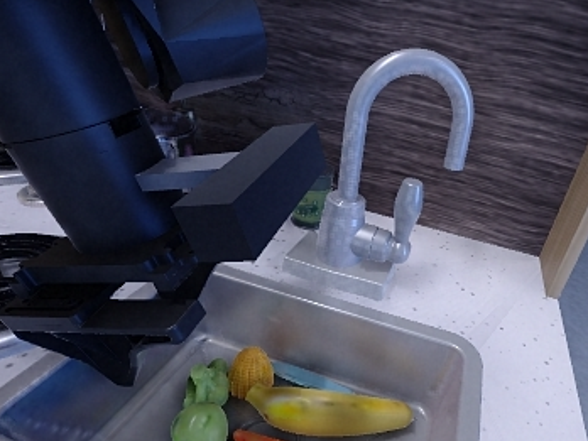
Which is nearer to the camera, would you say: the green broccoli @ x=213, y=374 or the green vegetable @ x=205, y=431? The green vegetable
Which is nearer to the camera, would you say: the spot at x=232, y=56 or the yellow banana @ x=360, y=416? The spot at x=232, y=56
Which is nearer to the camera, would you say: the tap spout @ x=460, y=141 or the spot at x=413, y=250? The tap spout @ x=460, y=141
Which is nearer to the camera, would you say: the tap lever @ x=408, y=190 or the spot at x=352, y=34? The tap lever @ x=408, y=190
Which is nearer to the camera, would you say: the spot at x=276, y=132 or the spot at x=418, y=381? The spot at x=276, y=132
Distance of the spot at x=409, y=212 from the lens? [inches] 11.7 in
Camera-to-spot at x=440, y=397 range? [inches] 11.2 in
